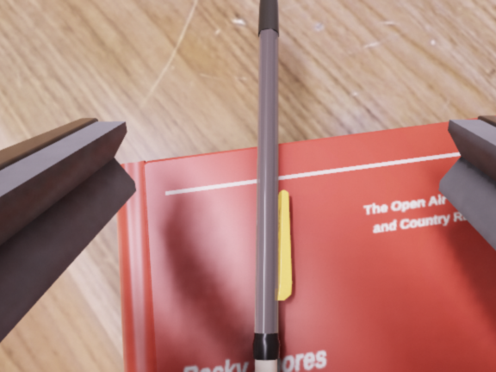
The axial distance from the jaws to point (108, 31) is 98 mm.
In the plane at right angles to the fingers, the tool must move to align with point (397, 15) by 56 mm right and 37 mm up.
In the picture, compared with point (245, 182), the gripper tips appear higher.
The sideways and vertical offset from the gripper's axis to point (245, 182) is 14 mm left and 19 mm down.
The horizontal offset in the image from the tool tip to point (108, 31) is 89 mm left.
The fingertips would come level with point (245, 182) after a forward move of 15 mm.
